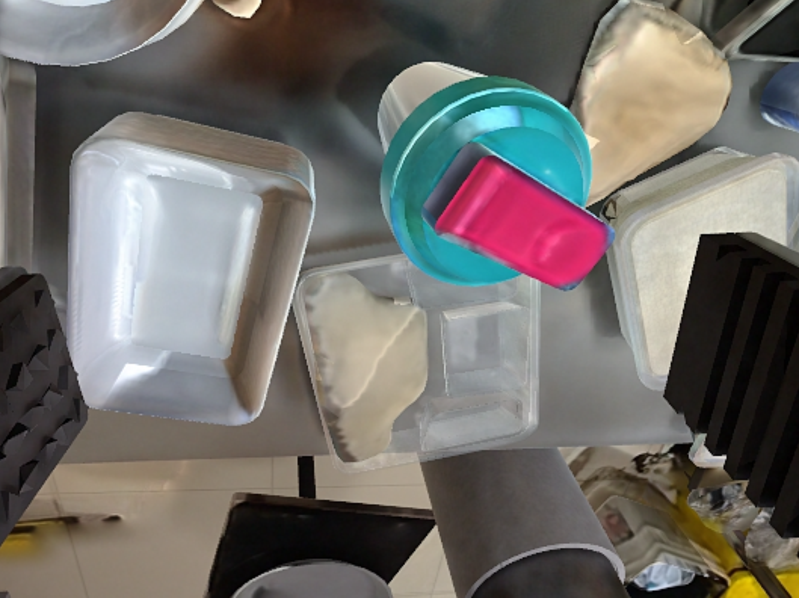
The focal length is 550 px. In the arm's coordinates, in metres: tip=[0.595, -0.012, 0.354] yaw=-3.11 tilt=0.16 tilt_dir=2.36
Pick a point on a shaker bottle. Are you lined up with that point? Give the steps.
Shaker bottle: at (499, 198)
Going straight down, the gripper lands at: (304, 39)
Offset right in the picture ≈ 0.067 m
Offset up in the picture ≈ -0.041 m
Picture right, in the arm's axes = (cos(yaw), sin(yaw)) = (cos(-3.11), sin(-3.11)) = (-1.000, -0.032)
Picture up, in the arm's axes = (-sin(yaw), cos(yaw)) = (0.032, -1.000)
Move = offset right × picture right + offset up × picture up = 0.067 × (-1.000, -0.032) + (-0.041) × (0.032, -1.000) = (-0.068, 0.039) m
Target = tip + move = (0.595, -0.012) + (-0.068, 0.039) = (0.527, 0.027) m
Length of the move = √((-0.068)² + 0.039²) = 0.078 m
Lined up (within 0.02 m)? 0.078 ≥ 0.02, so no
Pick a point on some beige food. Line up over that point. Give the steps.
Beige food: at (388, 358)
Going straight down, the gripper lands at: (304, 39)
Offset right in the picture ≈ 0.041 m
Offset up in the picture ≈ -0.223 m
Picture right, in the arm's axes = (cos(yaw), sin(yaw)) = (cos(-3.11), sin(-3.11)) = (-1.000, -0.032)
Picture up, in the arm's axes = (-sin(yaw), cos(yaw)) = (0.032, -1.000)
Move = offset right × picture right + offset up × picture up = 0.041 × (-1.000, -0.032) + (-0.223) × (0.032, -1.000) = (-0.048, 0.222) m
Target = tip + move = (0.595, -0.012) + (-0.048, 0.222) = (0.547, 0.210) m
Length of the move = √((-0.048)² + 0.222²) = 0.227 m
Lined up already (within 0.02 m)? 0.227 ≥ 0.02, so no
